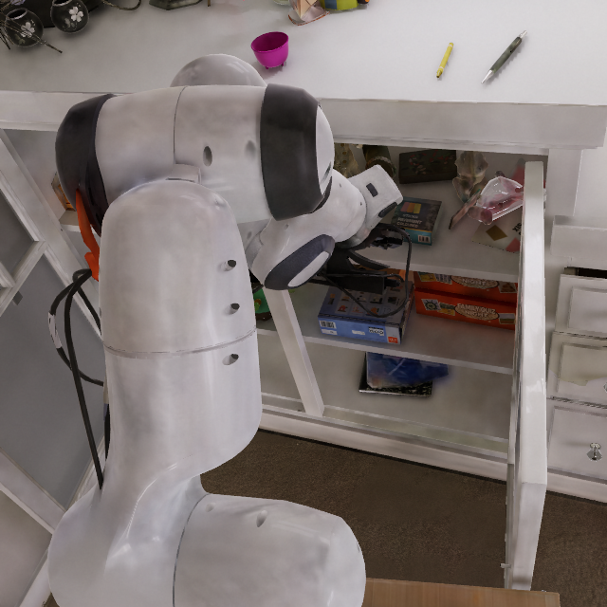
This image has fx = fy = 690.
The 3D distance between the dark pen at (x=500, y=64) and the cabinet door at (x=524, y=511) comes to 23 inches.
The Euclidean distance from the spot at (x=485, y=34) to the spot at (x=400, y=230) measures 13 inches.
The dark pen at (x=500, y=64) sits 37 inches from the camera.
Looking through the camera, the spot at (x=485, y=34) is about 40 inches away.
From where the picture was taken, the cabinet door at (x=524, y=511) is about 29 inches away.
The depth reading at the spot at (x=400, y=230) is 39 inches.
